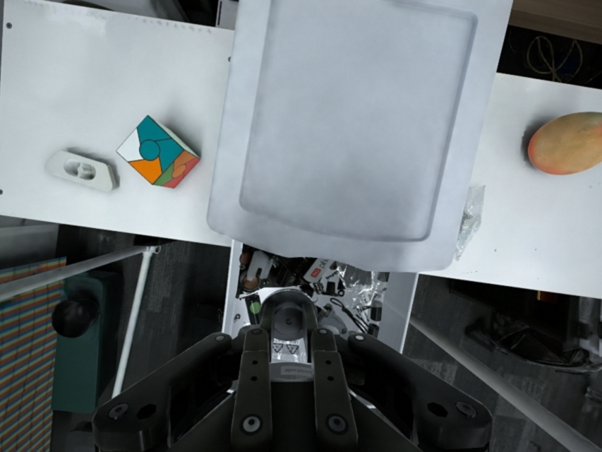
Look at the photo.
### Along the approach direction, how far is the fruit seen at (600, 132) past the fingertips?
10.5cm

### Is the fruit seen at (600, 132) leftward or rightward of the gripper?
Right

